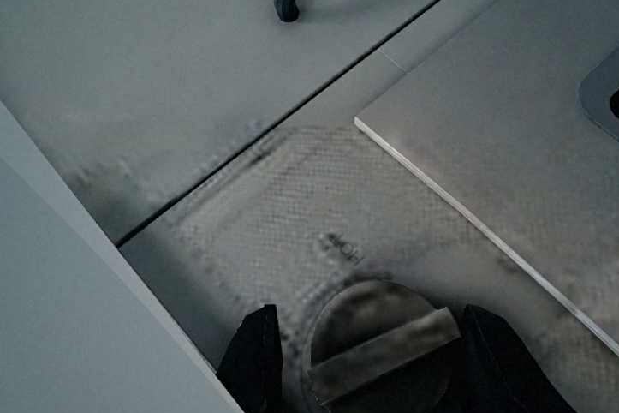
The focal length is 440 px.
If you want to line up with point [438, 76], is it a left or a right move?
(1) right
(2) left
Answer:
1
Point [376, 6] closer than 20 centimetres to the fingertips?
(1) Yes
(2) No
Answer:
1
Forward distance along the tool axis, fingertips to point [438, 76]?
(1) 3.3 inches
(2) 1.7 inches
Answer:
1
